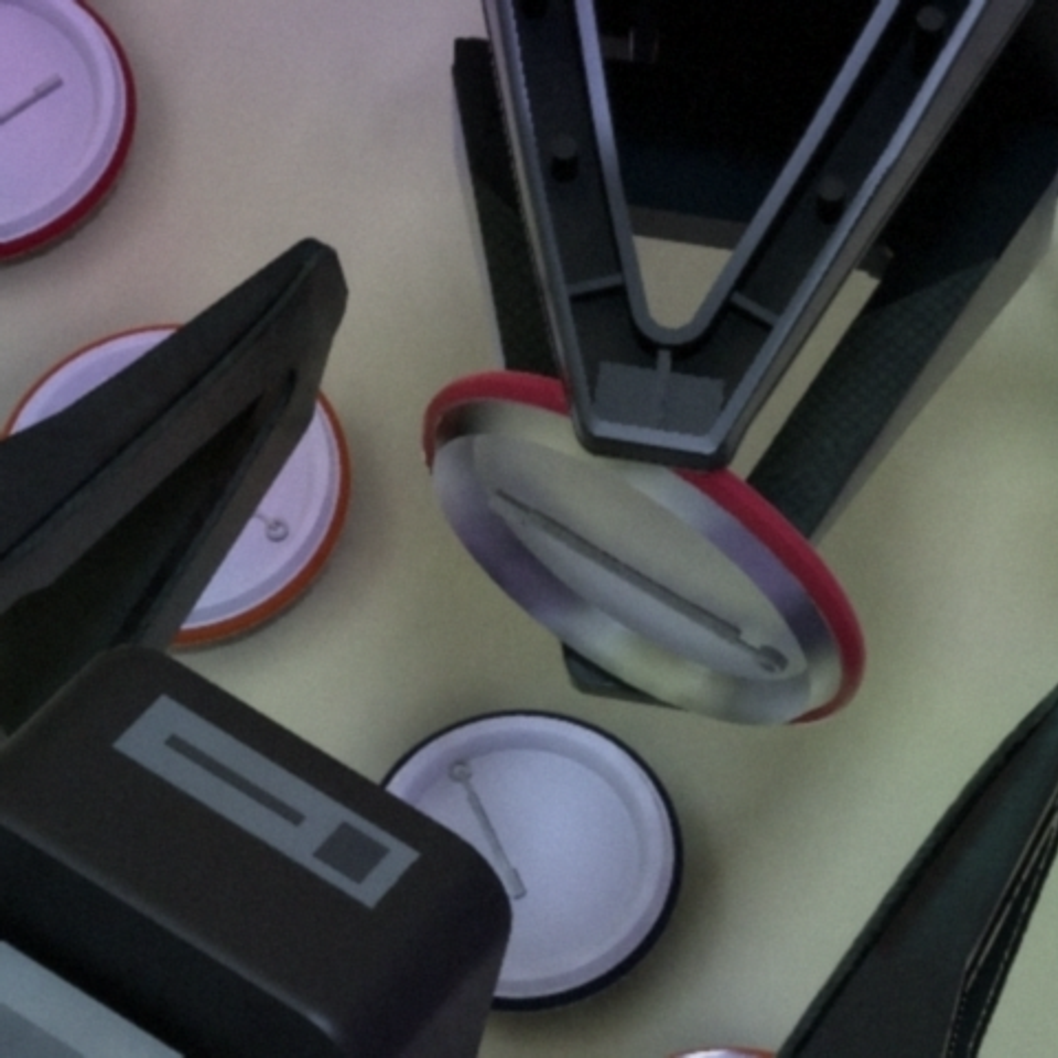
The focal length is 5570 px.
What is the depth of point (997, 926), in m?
0.524
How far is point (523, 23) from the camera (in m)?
0.539
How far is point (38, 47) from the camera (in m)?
0.814
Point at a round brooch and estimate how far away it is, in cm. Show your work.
Pixel: (724, 646)
Opposite edges: (421, 442), (866, 673)
Size in pixels = √((866 - 421)² + (673 - 442)²) = 501 px
Actual size ≈ 5.0 cm
Depth = focal length × actual size / size in pixels = 5570 × 5.0 / 501 = 55.6 cm
